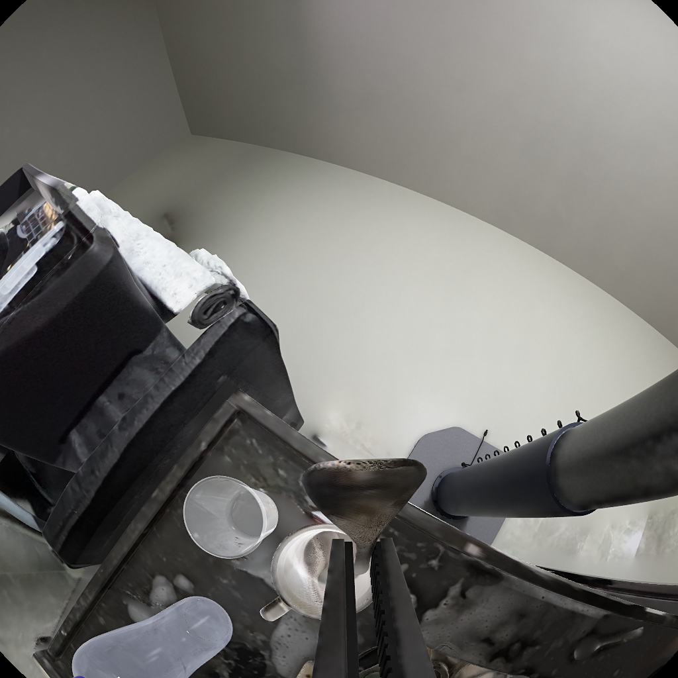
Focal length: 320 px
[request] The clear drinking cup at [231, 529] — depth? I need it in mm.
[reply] 284
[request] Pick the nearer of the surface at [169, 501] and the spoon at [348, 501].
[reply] spoon at [348, 501]
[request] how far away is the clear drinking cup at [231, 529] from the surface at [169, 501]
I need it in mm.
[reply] 84
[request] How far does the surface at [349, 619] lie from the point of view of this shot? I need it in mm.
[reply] 67
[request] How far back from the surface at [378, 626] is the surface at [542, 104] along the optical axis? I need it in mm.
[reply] 985
